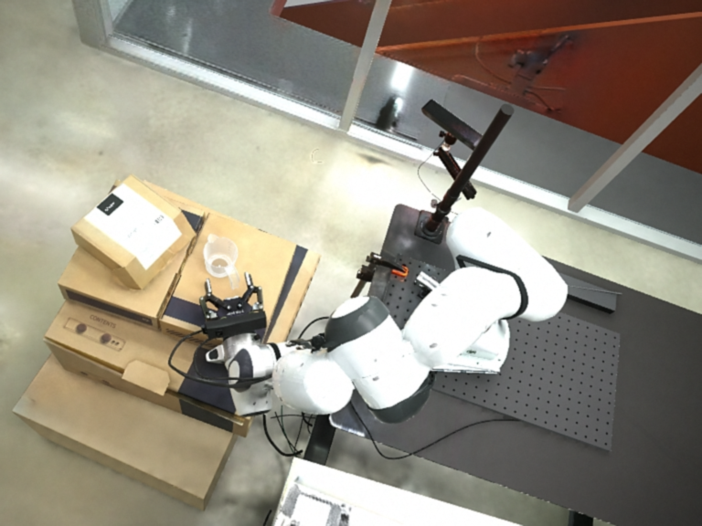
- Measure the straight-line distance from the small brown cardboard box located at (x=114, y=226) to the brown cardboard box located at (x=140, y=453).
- 2 ft
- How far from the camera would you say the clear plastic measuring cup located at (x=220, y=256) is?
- 5 ft
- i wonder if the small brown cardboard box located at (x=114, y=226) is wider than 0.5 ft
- Yes
